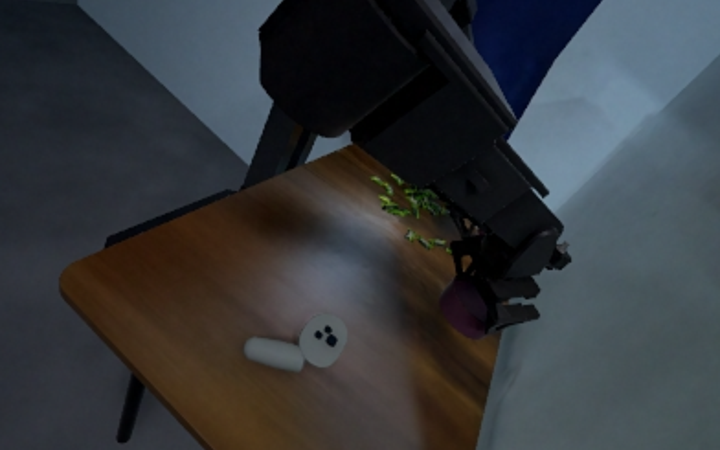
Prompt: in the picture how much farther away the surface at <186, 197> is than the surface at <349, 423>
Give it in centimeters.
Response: 115.5 centimeters

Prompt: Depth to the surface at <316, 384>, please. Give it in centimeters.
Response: 54.5 centimeters

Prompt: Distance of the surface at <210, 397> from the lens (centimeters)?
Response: 46.5 centimeters

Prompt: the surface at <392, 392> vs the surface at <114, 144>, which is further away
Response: The surface at <114, 144>

